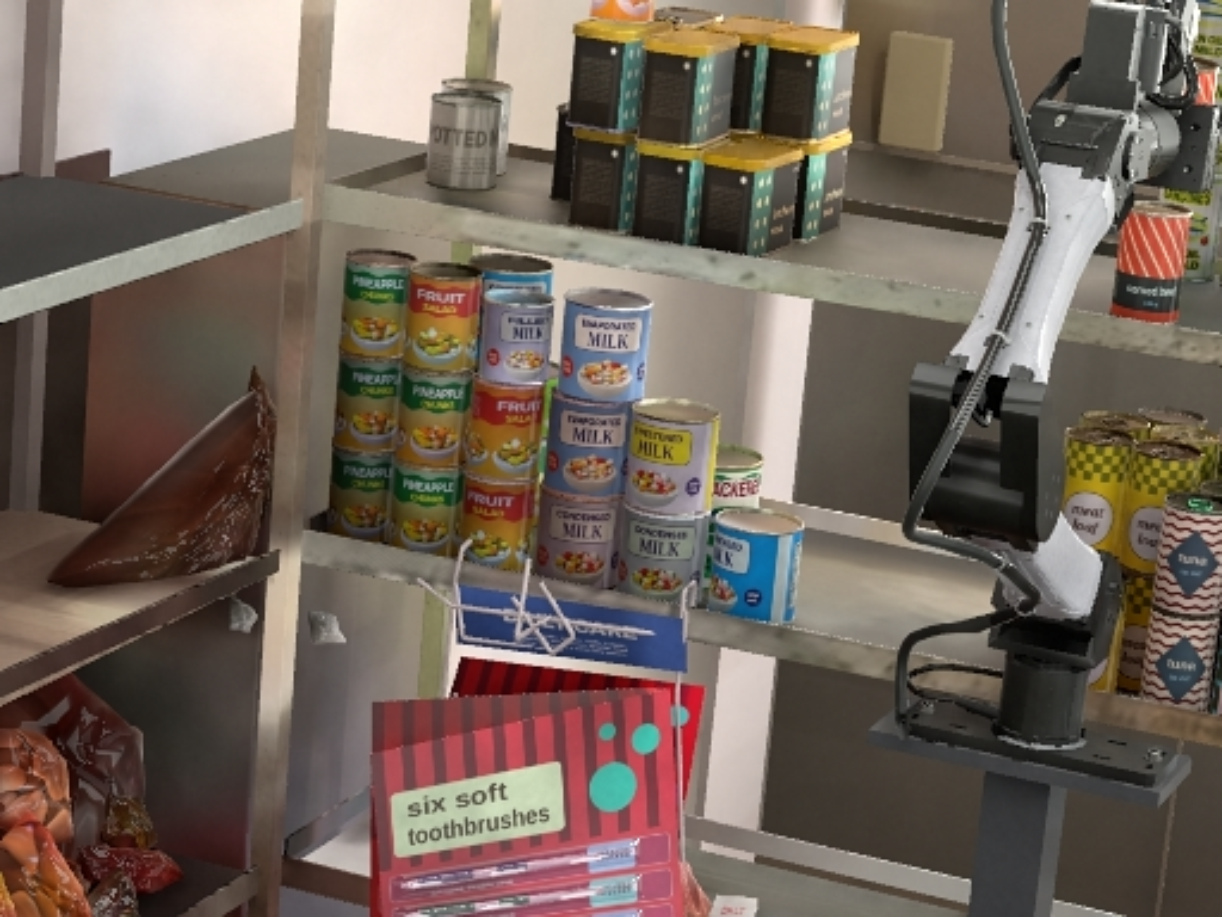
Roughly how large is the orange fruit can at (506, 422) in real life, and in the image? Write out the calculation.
Physical size ≈ 8.0 cm
Edges: (501, 482), (509, 387)
Size in the image = √((509 - 501)² + (482 - 387)²) = 95 px
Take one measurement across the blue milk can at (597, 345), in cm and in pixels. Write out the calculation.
Physical size ≈ 6.9 cm
Edges: (561, 342), (646, 350)
Size in the image = √((646 - 561)² + (350 - 342)²) = 85 px
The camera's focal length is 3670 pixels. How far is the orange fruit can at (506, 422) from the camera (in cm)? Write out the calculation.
Distance from the camera = focal length · physical size / size in the image = 3670 · 8.0 / 95 = 309.1 cm
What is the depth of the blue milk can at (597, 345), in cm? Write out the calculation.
Distance from the camera = focal length · physical size / size in the image = 3670 · 6.9 / 85 = 297.9 cm
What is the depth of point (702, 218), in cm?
291.9
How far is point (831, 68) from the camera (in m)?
2.987
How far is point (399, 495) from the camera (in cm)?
305.9
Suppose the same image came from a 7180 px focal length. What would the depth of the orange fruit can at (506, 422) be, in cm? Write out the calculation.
Distance from the camera = focal length · physical size / size in the image = 7180 · 8.0 / 95 = 604.6 cm
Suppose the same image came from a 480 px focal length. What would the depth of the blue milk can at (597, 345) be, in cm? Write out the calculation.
Distance from the camera = focal length · physical size / size in the image = 480 · 6.9 / 85 = 39.0 cm
